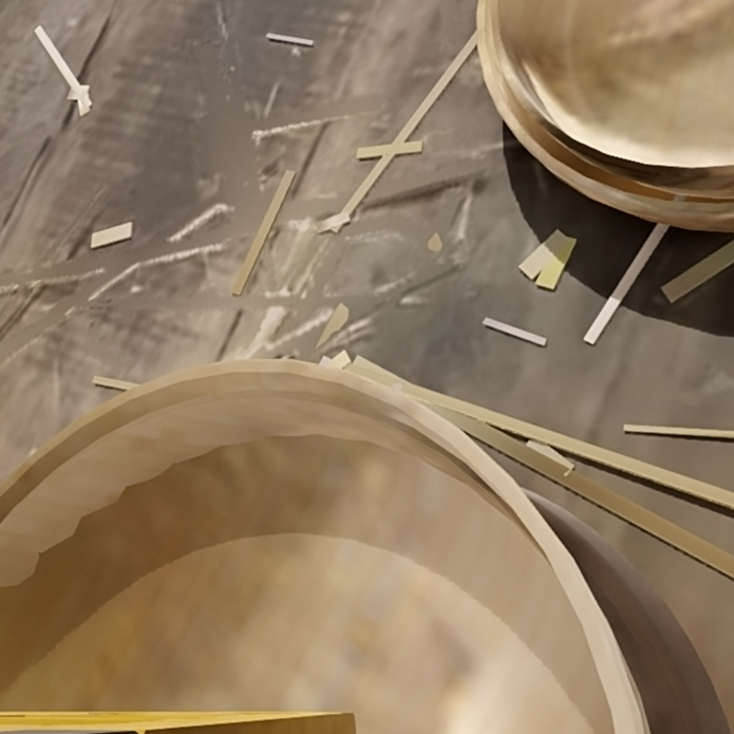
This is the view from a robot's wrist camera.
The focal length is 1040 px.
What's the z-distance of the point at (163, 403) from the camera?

20.5 centimeters

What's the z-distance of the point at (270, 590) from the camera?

20.6 centimeters

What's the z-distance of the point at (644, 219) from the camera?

28.7 centimeters

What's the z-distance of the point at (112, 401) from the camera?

20.6 centimeters

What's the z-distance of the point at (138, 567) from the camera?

22.5 centimeters

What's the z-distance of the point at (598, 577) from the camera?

18.9 centimeters

